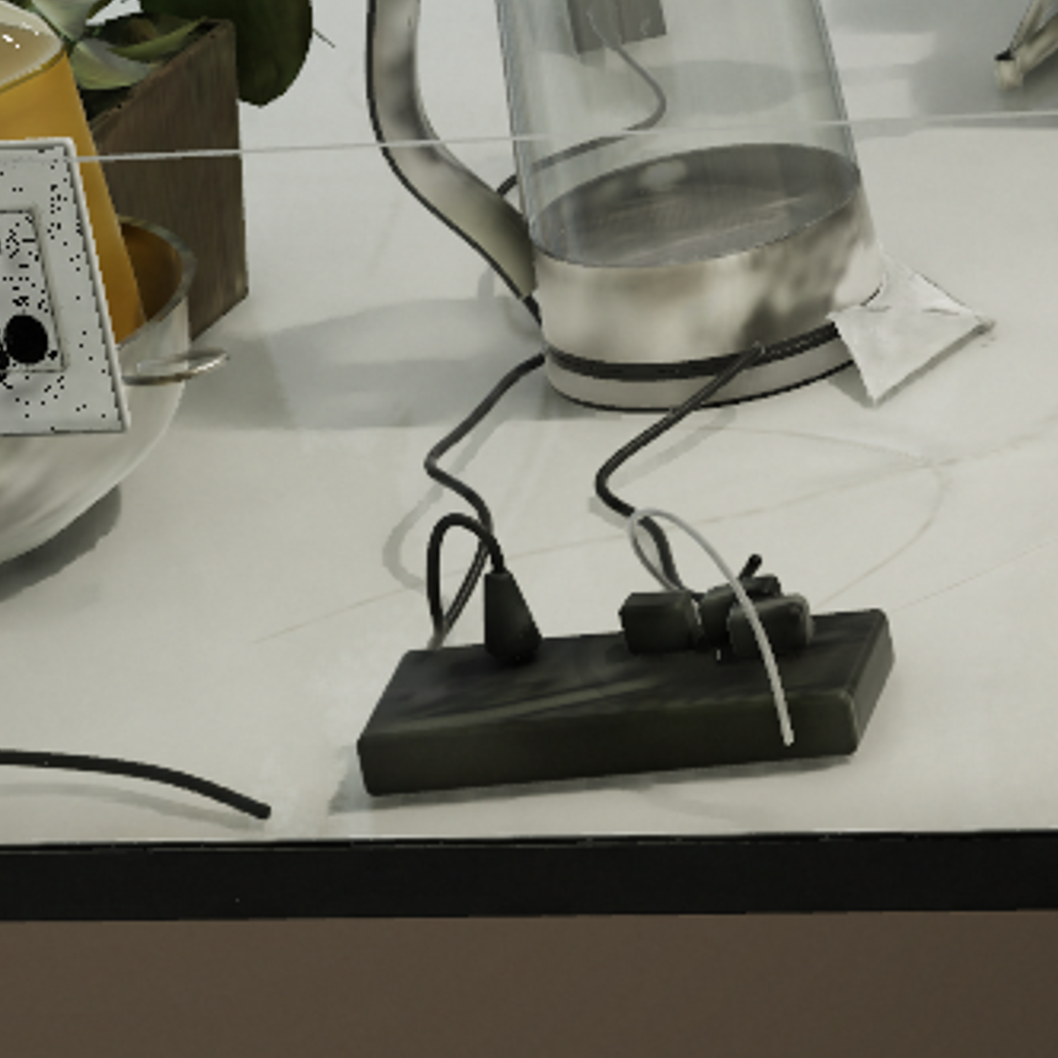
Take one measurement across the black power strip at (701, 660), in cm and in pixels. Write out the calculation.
Physical size ≈ 21.0 cm
Endpoints: (383, 688), (891, 644)
Size in the image = √((891 − 383)² + (688 − 644)²) = 510 px
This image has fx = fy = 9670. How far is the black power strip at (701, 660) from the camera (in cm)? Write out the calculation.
Distance = focal length × physical size ÷ size in the image = 9670 × 21.0 ÷ 510 = 398.2 cm
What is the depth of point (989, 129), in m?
4.556
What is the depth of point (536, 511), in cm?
419.6
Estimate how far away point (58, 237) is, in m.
3.836
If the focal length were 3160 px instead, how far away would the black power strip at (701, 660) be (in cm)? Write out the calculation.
Distance = focal length × physical size ÷ size in the image = 3160 × 21.0 ÷ 510 = 130.1 cm
